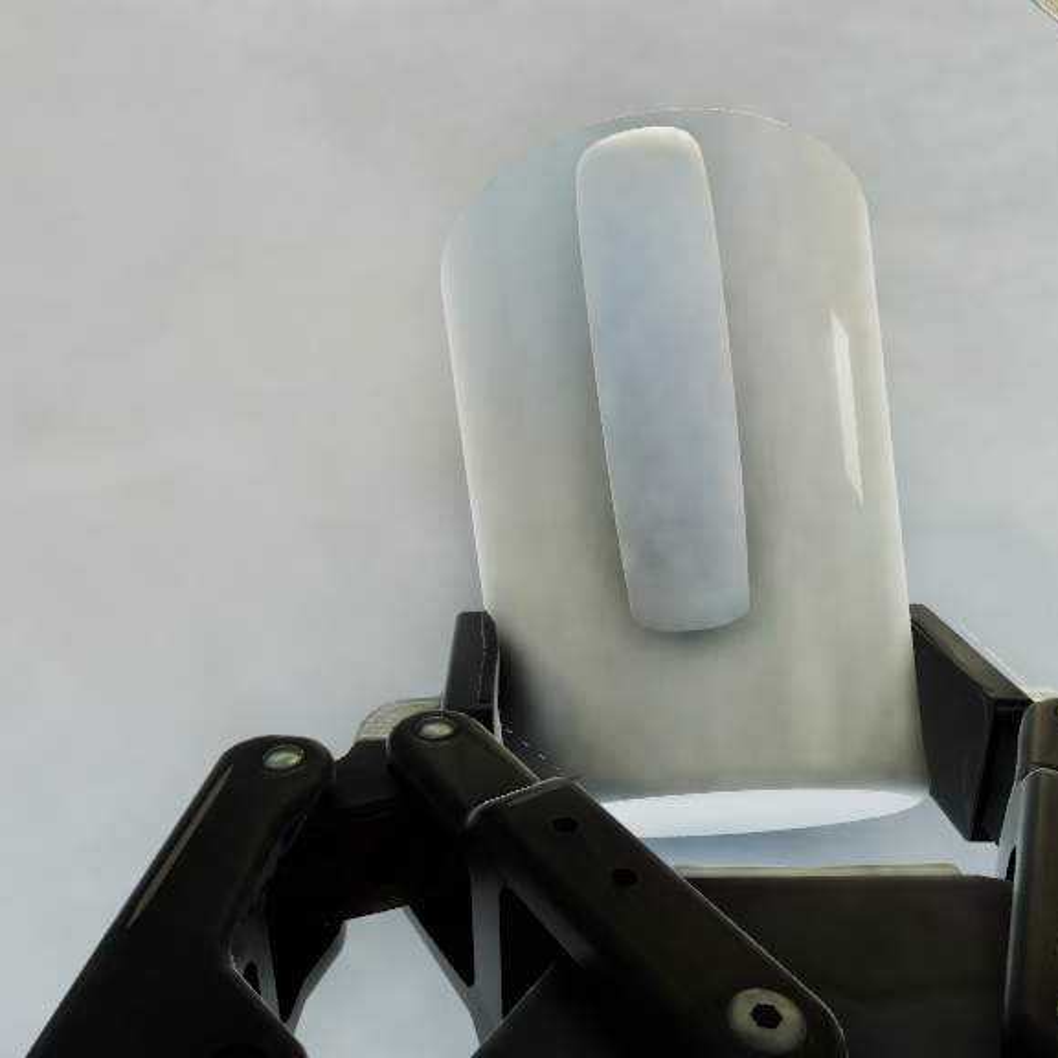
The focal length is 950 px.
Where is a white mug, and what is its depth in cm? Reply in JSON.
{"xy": [700, 537], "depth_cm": 11.4}
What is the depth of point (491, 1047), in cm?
7.8
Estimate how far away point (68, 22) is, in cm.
29.9
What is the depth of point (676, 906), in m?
0.083
